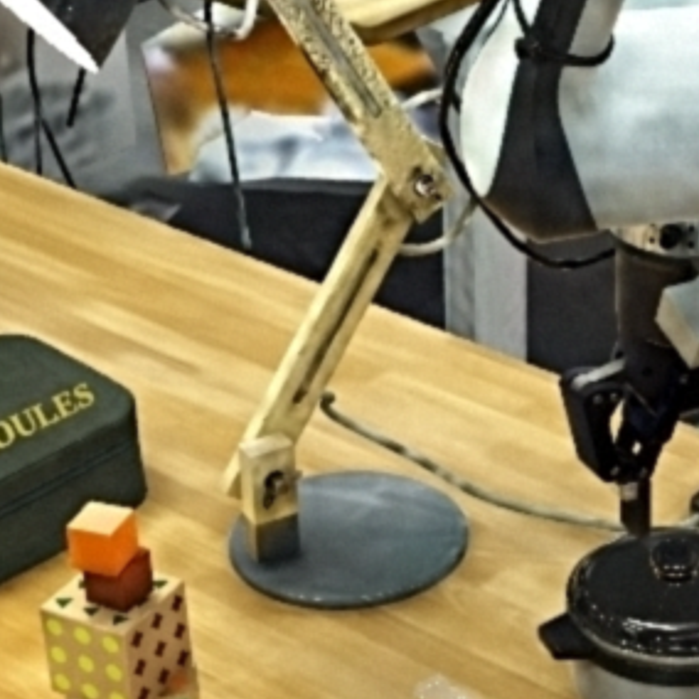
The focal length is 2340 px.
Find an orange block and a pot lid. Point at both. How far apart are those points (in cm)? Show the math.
Orange block: at (104, 550), depth ≈ 116.6 cm
Pot lid: at (678, 591), depth ≈ 128.2 cm
Offset in the image plane ≈ 29.5 cm
Depth offset = 128.2 − 116.6 = 11.6 cm
Straight-line distance = √(offset in the image plane² + depth offset²) = √(29.5² + 11.6²) = 31.7 cm
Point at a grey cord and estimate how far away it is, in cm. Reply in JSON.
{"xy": [387, 444], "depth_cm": 145.9}
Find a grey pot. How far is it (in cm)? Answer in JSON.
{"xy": [651, 685], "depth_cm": 126.3}
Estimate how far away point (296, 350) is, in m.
1.401
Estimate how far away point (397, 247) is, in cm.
140.6
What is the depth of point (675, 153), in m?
1.014
